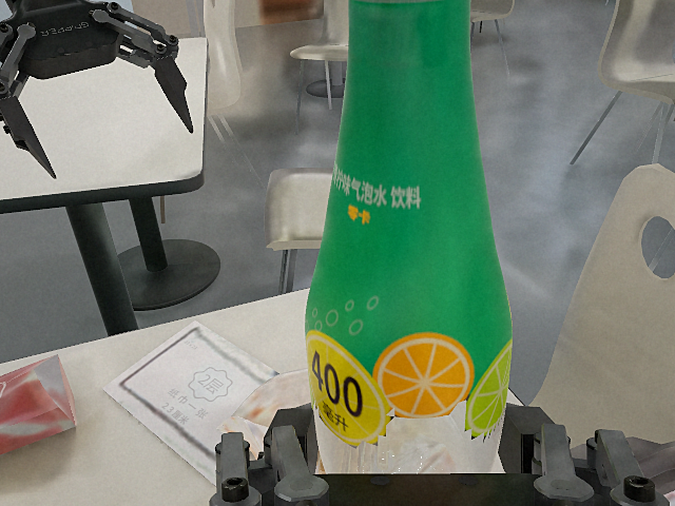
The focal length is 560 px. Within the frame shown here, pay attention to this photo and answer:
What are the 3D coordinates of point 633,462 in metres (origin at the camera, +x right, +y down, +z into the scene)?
(0.063, 0.045, 0.121)

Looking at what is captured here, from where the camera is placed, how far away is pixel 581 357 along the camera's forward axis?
0.773m

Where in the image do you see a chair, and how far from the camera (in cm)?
[297,228], 140.8 cm

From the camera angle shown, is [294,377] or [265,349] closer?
[294,377]

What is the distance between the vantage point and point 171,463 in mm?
478

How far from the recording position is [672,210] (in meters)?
0.626

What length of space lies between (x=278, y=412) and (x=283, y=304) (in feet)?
1.549

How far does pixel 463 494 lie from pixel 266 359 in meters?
0.471

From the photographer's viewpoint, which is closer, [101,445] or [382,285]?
[382,285]

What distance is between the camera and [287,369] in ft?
1.854

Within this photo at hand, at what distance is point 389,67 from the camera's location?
12.1cm

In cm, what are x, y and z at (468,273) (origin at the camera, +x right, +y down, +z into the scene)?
(3.3, 0.5, 14.2)

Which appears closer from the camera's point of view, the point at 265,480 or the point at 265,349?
the point at 265,480

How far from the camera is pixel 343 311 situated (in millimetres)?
150

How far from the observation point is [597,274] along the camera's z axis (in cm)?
70.8

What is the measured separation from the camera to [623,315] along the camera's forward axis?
0.694 meters

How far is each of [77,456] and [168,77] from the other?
331mm
